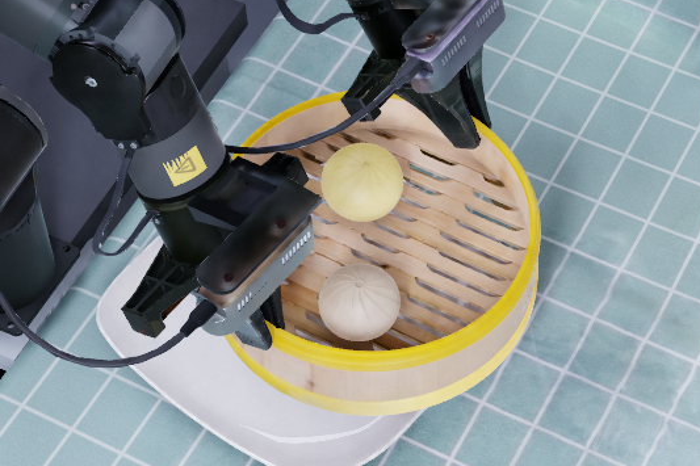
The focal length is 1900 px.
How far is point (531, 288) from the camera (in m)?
1.25
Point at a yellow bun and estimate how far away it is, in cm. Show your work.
Location: (359, 167)
Endpoints: (322, 182), (403, 182)
Size in the image = 403 - 322 = 81 px
True size ≈ 5.4 cm
Distance = focal length * true size / size in the image = 1900 * 5.4 / 81 = 126.7 cm
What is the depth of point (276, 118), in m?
1.29
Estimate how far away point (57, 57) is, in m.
1.03
